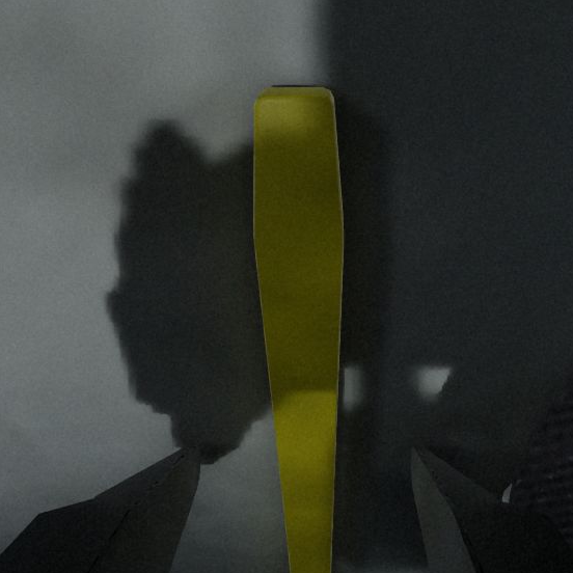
Input: Range to the yellow brush at [294, 301]? Tell me briefly.
Output: It's about 82 millimetres away.
Input: distance from camera to the spot at pixel [322, 157]? Tell me briefly.
Output: Roughly 70 millimetres.
Input: Based on this photo, what's the distance between the yellow brush at [294, 301] and the spot at pixel [284, 391]? Tell me briefly.
Output: Somewhere around 17 millimetres.
Input: distance from camera to the spot at pixel [284, 391]? Tell me briefly.
Output: It's roughly 91 millimetres from the lens.
Input: What depth would a depth sensor at the camera report for the spot at pixel [173, 509]? Tell me briefly.
Output: 90 millimetres or so.
Input: Judging from the image, how far is the spot at pixel [322, 157] from the spot at pixel [320, 438]? Tell me briefly.
Output: Estimated: 50 millimetres.
Input: What's the depth to the spot at pixel [320, 438]? Tell me briefly.
Output: About 96 millimetres.
Input: Next, the distance between the spot at pixel [141, 472] and the spot at pixel [455, 556]. Tell me briefly.
Output: About 48 millimetres apart.
